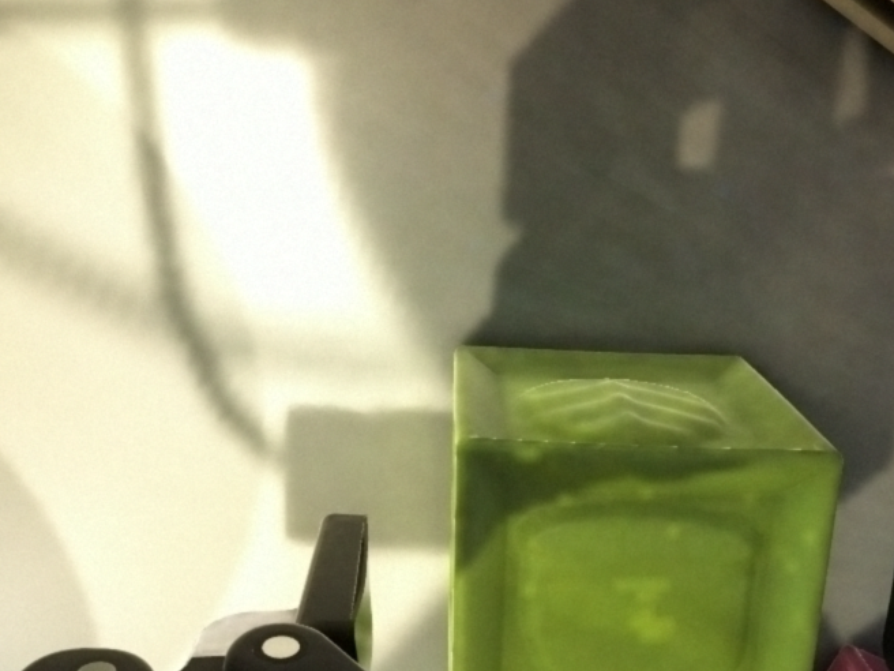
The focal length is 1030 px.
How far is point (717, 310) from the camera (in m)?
0.193
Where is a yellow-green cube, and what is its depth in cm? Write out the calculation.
Location: (687, 632)
Edges: (449, 554), (827, 569)
Span in pixels = sqrt((827 - 449)**2 + (569 - 554)**2) = 378 px
Real span ~ 5.4 cm
Distance = focal length * real span / span in pixels = 1030 * 5.4 / 378 = 14.7 cm
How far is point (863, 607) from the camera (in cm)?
20.9
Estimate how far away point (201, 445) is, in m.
0.202
